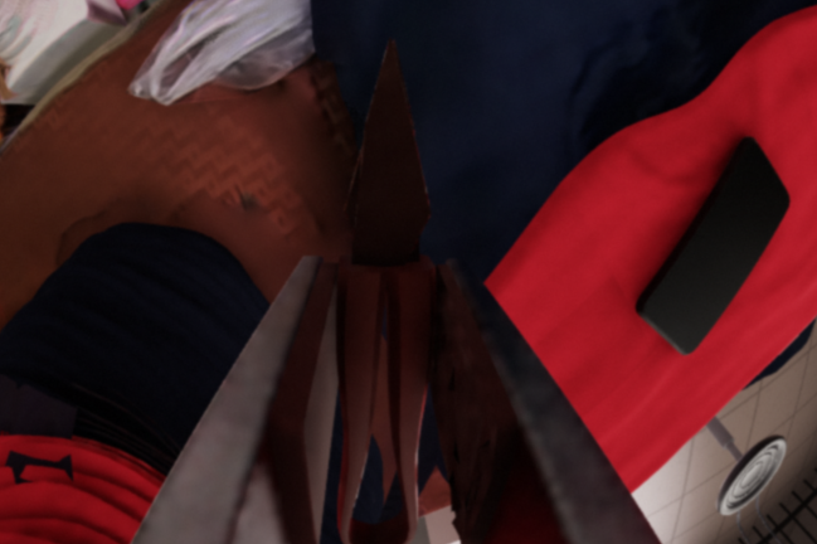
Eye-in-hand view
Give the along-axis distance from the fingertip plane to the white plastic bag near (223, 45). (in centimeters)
Close to 19.0 cm.
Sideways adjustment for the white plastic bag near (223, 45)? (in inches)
Roughly 3.7 in to the left for the white plastic bag near (223, 45).
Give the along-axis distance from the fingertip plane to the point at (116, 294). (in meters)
Roughly 0.150 m ahead of the tips.
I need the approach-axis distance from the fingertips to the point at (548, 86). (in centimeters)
Estimated 16.1 cm.
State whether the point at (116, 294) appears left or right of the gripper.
It's left for the point at (116, 294).
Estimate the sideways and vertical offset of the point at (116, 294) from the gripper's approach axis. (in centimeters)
The alignment correction needed for the point at (116, 294) in gripper coordinates is 16.7 cm to the left and 6.2 cm down.
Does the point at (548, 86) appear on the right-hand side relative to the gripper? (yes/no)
yes
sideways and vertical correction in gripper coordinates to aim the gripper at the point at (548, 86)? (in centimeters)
In the gripper's own frame, pointing the fingers straight at the point at (548, 86) calls for a shift of 9.5 cm to the right and 5.9 cm up.
